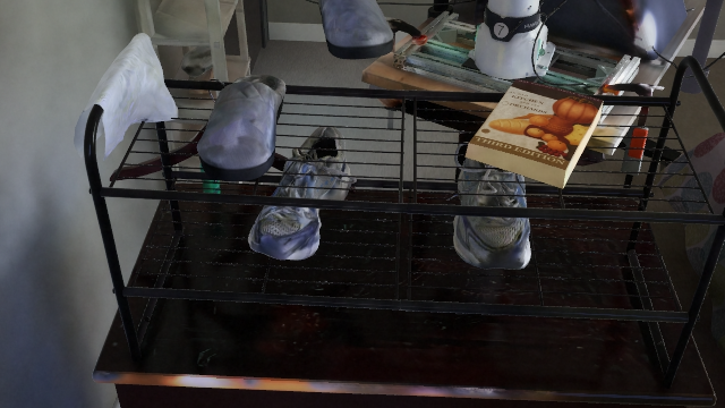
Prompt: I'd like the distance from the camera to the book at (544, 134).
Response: 1.12 metres.

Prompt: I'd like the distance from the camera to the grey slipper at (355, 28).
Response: 1.18 metres.

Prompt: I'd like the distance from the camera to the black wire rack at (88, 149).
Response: 1.02 metres.

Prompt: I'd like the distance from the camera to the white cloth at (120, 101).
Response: 1.09 metres.

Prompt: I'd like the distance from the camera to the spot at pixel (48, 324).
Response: 1.66 metres.

